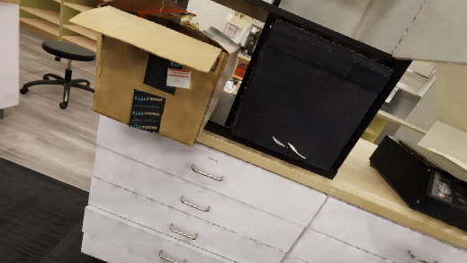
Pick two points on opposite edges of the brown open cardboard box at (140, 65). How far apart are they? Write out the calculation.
Actual size ≈ 32.5 cm
Opposite edges: (112, 118), (175, 1)
Size in pixels = √((175 - 112)² + (118 - 1)²) = 133 px
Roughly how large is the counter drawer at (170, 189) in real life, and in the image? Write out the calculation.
Actual size ≈ 76.0 cm
Opposite edges: (94, 159), (295, 240)
Size in pixels = √((295 - 94)² + (240 - 159)²) = 217 px
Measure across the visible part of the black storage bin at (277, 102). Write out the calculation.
Actual size ≈ 32.7 cm
Opposite edges: (285, 155), (334, 43)
Size in pixels = √((334 - 285)² + (155 - 43)²) = 122 px
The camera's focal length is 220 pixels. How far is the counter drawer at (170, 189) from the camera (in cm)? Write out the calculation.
Depth = focal length · actual size / size in pixels = 220 · 76.0 / 217 = 77.1 cm
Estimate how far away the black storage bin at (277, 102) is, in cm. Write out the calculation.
Depth = focal length · actual size / size in pixels = 220 · 32.7 / 122 = 59.0 cm
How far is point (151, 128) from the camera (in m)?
0.500
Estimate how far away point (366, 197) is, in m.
0.713
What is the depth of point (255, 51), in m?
0.598
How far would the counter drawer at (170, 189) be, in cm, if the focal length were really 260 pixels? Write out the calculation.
Depth = focal length · actual size / size in pixels = 260 · 76.0 / 217 = 91.1 cm
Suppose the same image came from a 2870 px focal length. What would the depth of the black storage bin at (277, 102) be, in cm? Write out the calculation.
Depth = focal length · actual size / size in pixels = 2870 · 32.7 / 122 = 769.3 cm
